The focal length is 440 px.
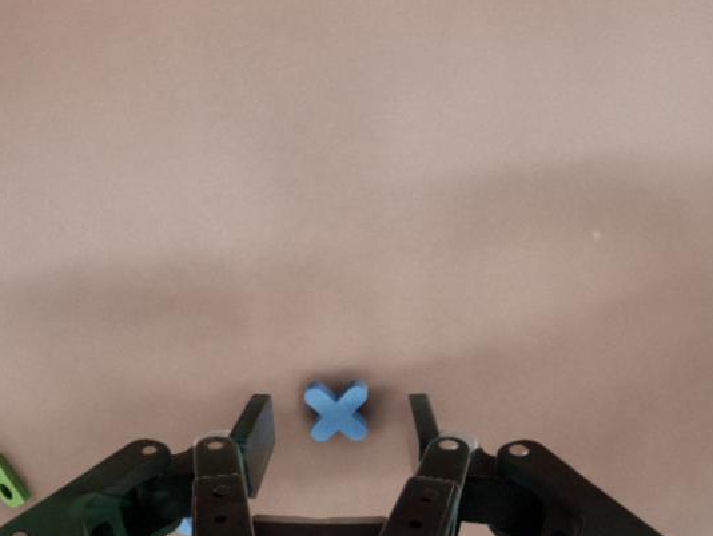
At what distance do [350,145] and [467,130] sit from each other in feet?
0.149

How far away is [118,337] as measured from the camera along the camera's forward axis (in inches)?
6.85

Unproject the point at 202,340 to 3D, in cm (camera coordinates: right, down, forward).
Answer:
(-6.3, 3.0, 17.4)

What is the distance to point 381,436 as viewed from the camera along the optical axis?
0.180 metres

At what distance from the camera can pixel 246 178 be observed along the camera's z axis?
0.163 meters

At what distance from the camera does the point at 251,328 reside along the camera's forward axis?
17.2 cm

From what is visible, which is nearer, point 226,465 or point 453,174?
point 226,465

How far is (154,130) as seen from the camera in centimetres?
16.0

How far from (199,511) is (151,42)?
171 mm

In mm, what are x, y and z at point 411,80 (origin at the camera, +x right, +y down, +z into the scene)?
(21, -71, 157)

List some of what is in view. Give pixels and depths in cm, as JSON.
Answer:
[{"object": "green letter", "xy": [18, 493], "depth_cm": 18.3}]

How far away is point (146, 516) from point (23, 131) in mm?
174

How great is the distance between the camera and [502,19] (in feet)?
0.499

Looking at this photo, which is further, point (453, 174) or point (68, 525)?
point (453, 174)

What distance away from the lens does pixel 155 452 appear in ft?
0.343

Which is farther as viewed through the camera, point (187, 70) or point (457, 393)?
point (457, 393)

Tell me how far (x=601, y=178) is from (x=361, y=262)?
10.6 cm

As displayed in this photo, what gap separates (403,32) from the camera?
154 mm
